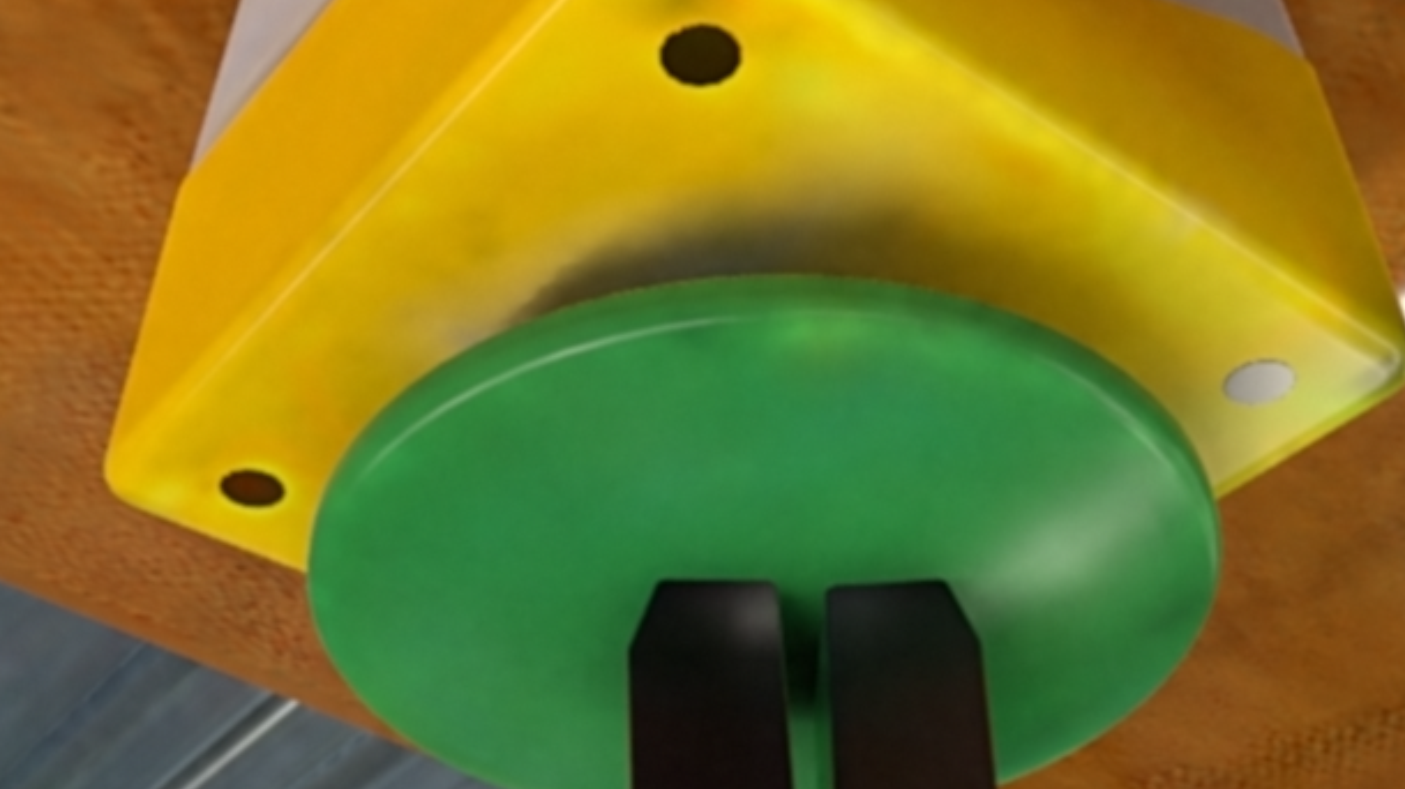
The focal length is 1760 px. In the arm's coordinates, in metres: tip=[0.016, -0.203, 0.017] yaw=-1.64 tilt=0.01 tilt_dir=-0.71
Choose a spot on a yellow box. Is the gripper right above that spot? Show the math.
Yellow box: at (723, 158)
Where the gripper would land: (774, 488)
Offset right in the picture ≈ -0.004 m
Offset up in the picture ≈ 0.026 m
Picture right, in the arm's axes = (cos(yaw), sin(yaw)) = (cos(-1.64), sin(-1.64)) = (-0.069, -0.998)
Picture up, in the arm's axes = (-sin(yaw), cos(yaw)) = (0.998, -0.069)
Move = offset right × picture right + offset up × picture up = -0.004 × (-0.069, -0.998) + 0.026 × (0.998, -0.069) = (0.026, 0.002) m
New position = tip + move = (0.016, -0.203) + (0.026, 0.002) = (0.042, -0.201) m
Distance to move = √(0.026² + 0.002²) = 0.026 m
Lined up (within 0.02 m)? 0.026 ≥ 0.02, so no
